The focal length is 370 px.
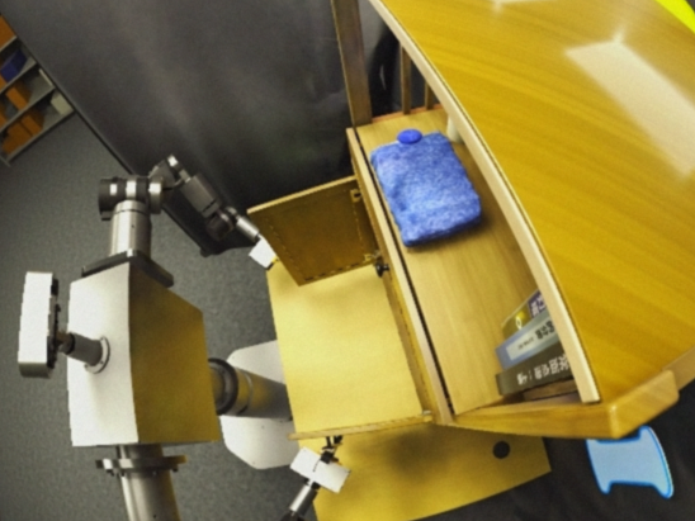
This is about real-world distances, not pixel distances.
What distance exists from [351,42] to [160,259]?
2320mm

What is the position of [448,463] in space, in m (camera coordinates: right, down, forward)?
(0.321, 0.655, 1.035)

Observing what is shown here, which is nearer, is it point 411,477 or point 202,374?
point 202,374

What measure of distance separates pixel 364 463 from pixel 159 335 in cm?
79.3

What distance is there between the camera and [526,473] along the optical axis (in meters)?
0.975

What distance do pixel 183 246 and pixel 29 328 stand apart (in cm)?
218.7

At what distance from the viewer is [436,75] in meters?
0.196

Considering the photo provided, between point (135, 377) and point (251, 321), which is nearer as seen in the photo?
point (135, 377)

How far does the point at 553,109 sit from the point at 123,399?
643 mm

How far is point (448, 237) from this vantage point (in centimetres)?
56.8

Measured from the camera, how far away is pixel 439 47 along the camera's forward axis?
20.4cm

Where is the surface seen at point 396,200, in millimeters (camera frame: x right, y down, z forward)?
(73, -90, 547)

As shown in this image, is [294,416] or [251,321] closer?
[294,416]

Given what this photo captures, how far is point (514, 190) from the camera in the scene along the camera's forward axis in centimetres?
15.4

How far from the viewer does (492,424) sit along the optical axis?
0.270 metres

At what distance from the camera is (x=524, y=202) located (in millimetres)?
151

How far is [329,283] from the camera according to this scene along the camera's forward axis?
1349 mm

